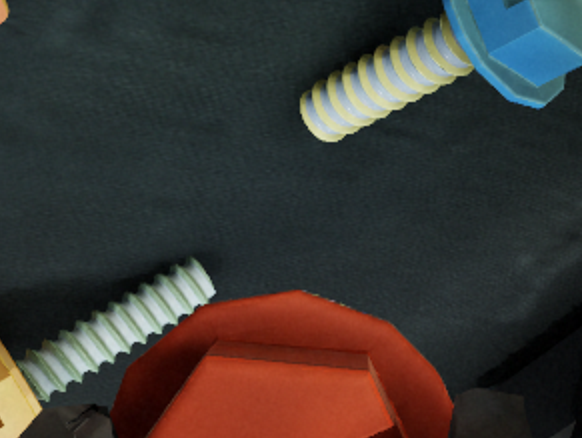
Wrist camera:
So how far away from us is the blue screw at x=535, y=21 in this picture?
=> 209 mm.
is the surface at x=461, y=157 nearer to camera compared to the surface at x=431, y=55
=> Nope.
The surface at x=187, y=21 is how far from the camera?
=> 228 mm.
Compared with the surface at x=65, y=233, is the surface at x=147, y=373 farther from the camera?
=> Nope.
